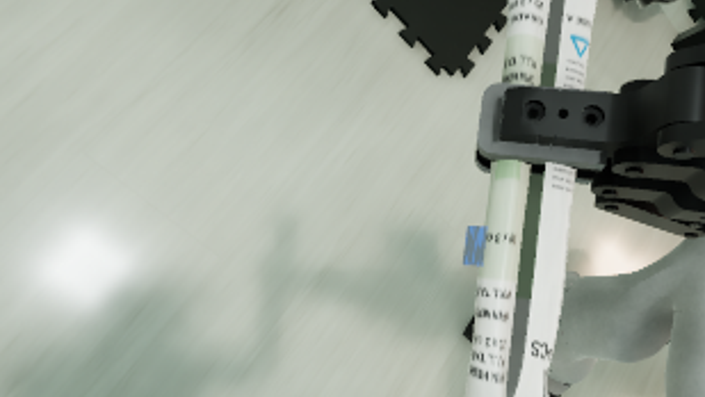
Can you measure the white printed tube at [525, 261] to the point at [377, 311] (millimetres)? Say it as you would aloud. six hundred one millimetres
Need to know if the point at [512, 375] is further from the camera than the point at [690, 395]. no
The white printed tube at [525, 261] — depth (millimetres)? Say it as you would aloud. one hundred sixty-three millimetres
What's the camera's distance to the point at [320, 281] (millimetres)? Say it as you would aloud. seven hundred twenty-three millimetres
I need to know which of the point at [195, 261] and the point at [500, 62] is farther from the camera. the point at [500, 62]
How far is it from the point at [500, 62] over to the point at [195, 261] (millimetres)? Say it as you would aloud. five hundred seventy-five millimetres
